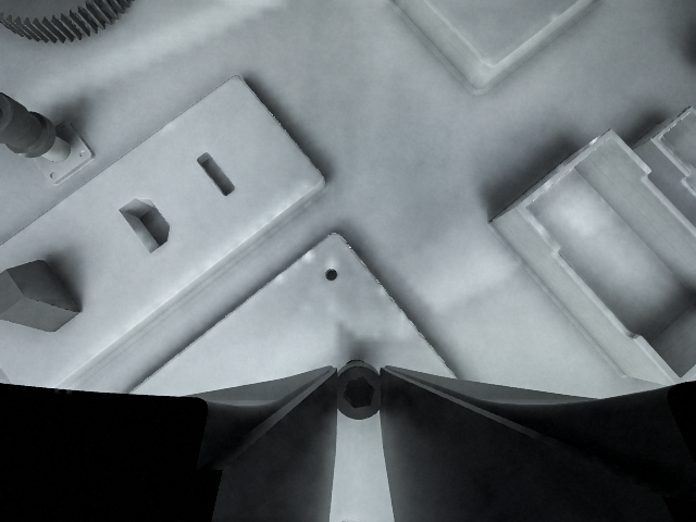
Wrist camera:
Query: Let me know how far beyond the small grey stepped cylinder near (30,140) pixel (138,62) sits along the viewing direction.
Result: About 0.022 meters.
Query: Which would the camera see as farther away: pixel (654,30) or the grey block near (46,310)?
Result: Pixel (654,30).
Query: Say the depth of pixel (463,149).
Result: About 0.127 meters.
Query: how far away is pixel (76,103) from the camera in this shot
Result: About 0.131 meters.
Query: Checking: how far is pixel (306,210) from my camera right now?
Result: About 0.124 meters.
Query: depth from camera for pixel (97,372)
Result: About 0.118 meters.
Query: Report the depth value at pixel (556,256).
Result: About 0.104 meters.
